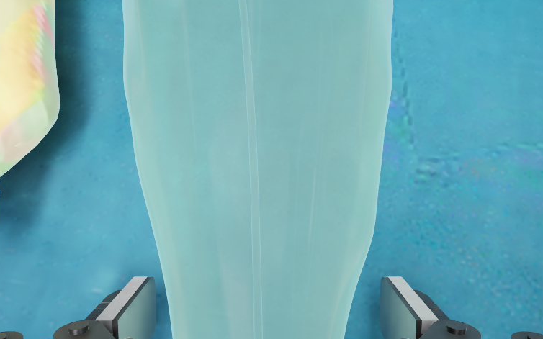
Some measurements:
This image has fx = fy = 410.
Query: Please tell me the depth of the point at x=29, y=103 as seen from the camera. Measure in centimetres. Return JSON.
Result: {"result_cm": 15.5}
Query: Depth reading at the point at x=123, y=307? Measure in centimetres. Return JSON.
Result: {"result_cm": 12.3}
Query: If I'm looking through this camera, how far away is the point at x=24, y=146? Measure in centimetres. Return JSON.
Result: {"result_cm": 16.3}
